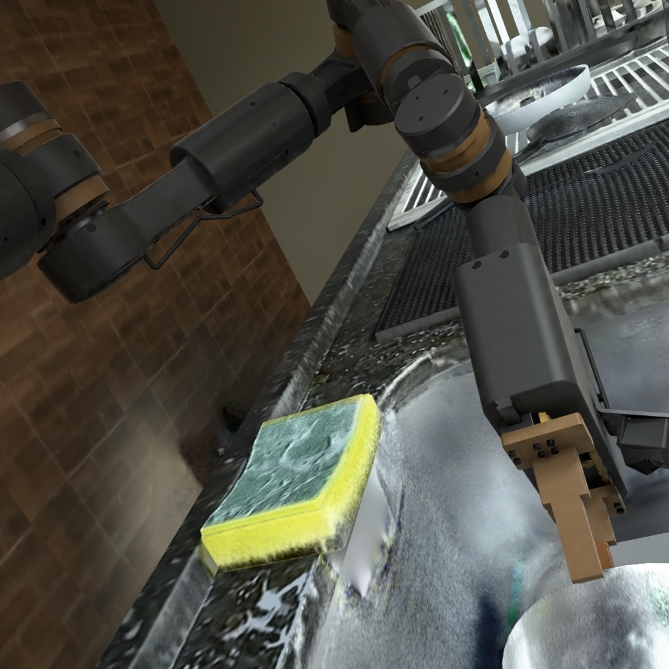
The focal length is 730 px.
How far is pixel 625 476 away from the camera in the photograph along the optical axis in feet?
1.88

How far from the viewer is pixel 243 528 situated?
39.7 centimetres

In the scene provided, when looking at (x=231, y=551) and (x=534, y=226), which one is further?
(x=534, y=226)

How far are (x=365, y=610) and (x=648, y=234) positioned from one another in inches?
13.42

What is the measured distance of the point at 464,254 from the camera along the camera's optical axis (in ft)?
2.28

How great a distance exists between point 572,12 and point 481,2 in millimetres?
186

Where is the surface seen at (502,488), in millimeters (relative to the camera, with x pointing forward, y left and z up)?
(597, -138, -126)

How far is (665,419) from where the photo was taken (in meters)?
0.35

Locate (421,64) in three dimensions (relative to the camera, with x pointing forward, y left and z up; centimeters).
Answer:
(53.7, -6.4, 19.9)

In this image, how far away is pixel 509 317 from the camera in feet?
1.17

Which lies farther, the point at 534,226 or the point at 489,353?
the point at 534,226

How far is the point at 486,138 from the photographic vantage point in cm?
46.9

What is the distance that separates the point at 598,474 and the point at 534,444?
79 millimetres

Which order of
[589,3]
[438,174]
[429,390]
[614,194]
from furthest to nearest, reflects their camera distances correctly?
[589,3]
[614,194]
[429,390]
[438,174]

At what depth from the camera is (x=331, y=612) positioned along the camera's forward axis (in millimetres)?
389

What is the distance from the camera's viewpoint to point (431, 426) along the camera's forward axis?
56.7 cm
